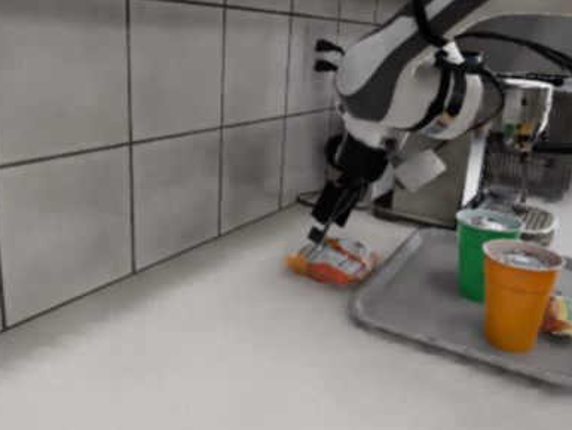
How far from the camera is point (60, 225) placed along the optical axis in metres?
0.679

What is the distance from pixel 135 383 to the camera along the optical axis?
0.577m

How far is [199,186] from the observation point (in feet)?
2.938

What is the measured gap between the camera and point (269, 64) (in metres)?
0.983

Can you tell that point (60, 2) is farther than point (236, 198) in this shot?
No

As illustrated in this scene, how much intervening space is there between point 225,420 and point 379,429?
0.149 m

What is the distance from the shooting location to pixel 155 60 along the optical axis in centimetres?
74.7

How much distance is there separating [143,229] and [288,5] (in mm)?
515

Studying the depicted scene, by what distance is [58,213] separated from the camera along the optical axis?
67.3 centimetres

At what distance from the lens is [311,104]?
114.9 cm

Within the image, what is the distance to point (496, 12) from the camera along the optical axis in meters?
0.478

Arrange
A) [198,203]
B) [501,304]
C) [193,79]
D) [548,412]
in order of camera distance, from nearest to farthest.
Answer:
1. [548,412]
2. [501,304]
3. [193,79]
4. [198,203]

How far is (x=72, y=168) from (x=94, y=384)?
267 millimetres

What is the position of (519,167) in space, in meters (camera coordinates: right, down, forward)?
(0.581, -0.121, 1.330)

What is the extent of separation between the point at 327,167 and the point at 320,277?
516 mm

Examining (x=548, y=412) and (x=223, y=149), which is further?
(x=223, y=149)

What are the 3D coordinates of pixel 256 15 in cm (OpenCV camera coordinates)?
(-5.3, -35.5, 91.6)
